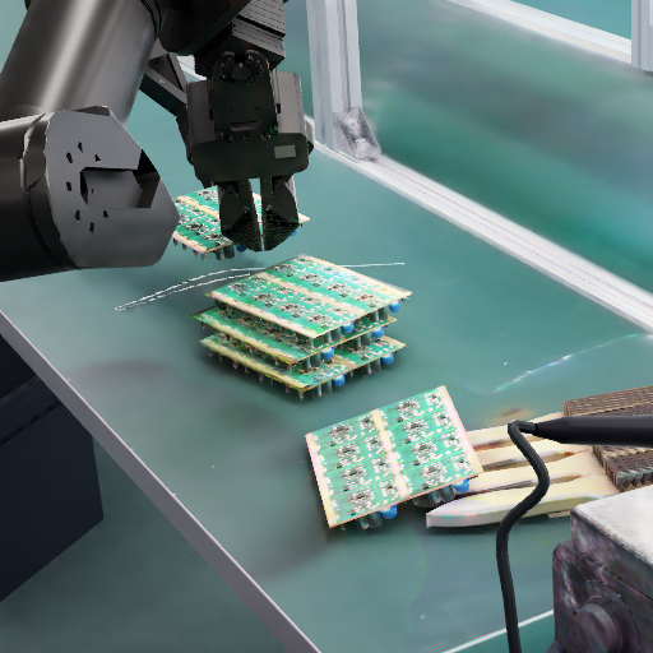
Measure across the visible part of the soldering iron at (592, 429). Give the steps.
Physical size ≈ 1.3 cm
Edge pixels: (592, 415), (592, 445)
Size in pixels = 445 - 415 = 30 px
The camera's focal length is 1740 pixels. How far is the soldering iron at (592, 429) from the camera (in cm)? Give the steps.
Distance from the camera = focal length × physical size / size in pixels = 1740 × 1.3 / 30 = 75.4 cm
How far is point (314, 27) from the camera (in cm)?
164.7
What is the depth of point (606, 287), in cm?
133.3
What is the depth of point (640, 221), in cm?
146.6
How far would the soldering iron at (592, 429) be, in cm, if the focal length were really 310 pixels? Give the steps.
Distance from the camera = focal length × physical size / size in pixels = 310 × 1.3 / 30 = 13.4 cm
